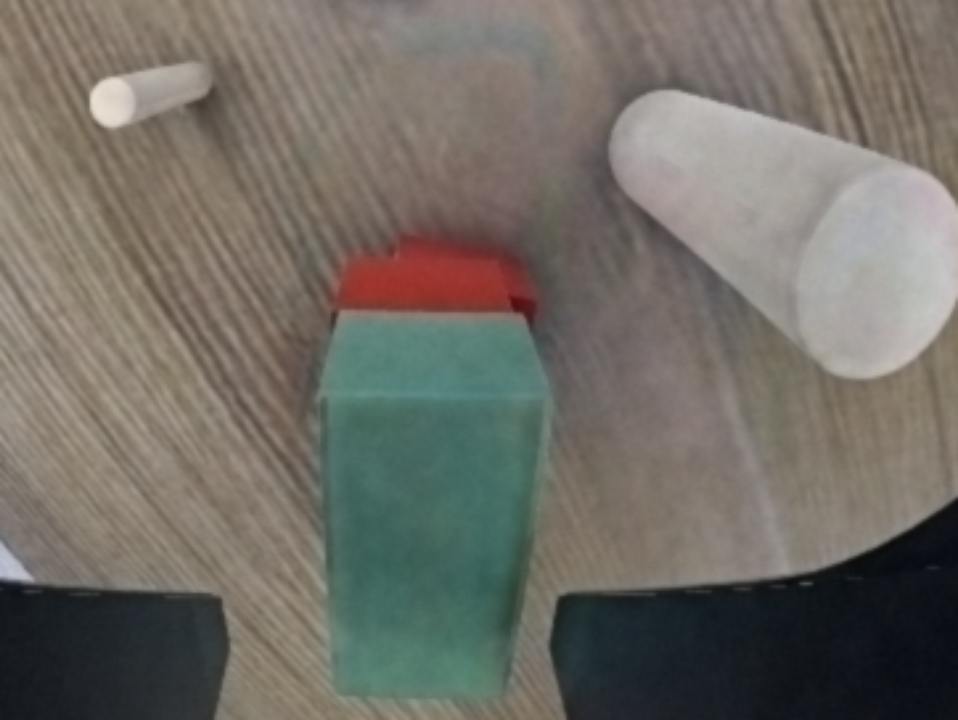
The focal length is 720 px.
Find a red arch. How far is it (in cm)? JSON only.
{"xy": [366, 273], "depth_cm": 13.2}
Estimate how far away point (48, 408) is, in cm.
19.4
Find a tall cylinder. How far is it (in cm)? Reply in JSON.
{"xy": [840, 281], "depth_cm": 7.5}
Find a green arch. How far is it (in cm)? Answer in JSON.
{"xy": [432, 541], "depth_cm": 9.6}
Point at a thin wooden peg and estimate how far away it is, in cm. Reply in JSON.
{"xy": [107, 107], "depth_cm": 11.4}
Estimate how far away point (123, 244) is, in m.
0.175
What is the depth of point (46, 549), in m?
0.214
